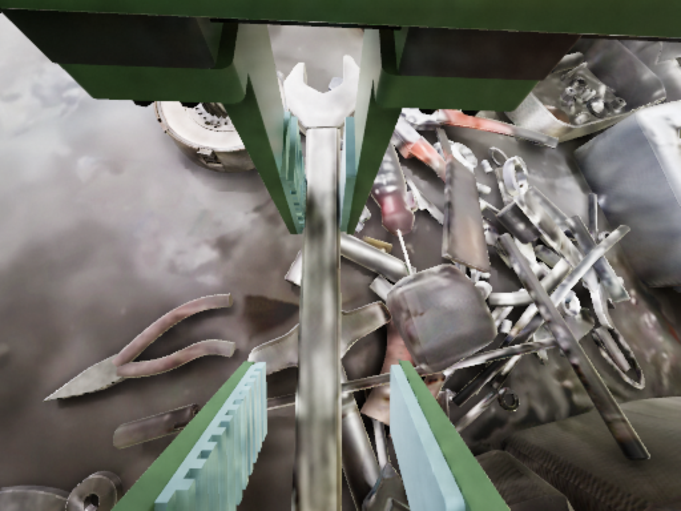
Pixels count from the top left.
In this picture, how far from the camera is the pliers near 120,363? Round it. Approximately 8in
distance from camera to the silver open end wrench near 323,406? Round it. Approximately 4in
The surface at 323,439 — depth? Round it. Approximately 4in
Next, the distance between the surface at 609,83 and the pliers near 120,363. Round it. Approximately 24in
